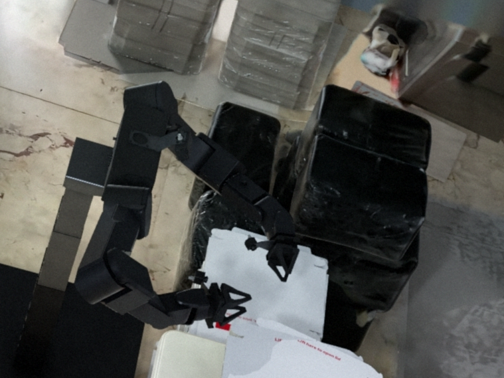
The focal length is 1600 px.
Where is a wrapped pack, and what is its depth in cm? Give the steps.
Pixel: (352, 193)
Edge pixels: (344, 245), (376, 153)
Size in the image = sqrt((376 - 344)^2 + (245 - 153)^2) = 97 px
Actual size: about 30.4 cm
Depth = focal length * actual size / size in the image = 1600 * 30.4 / 97 = 501.4 cm
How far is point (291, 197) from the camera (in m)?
5.27
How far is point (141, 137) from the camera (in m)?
3.99
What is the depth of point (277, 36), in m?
5.85
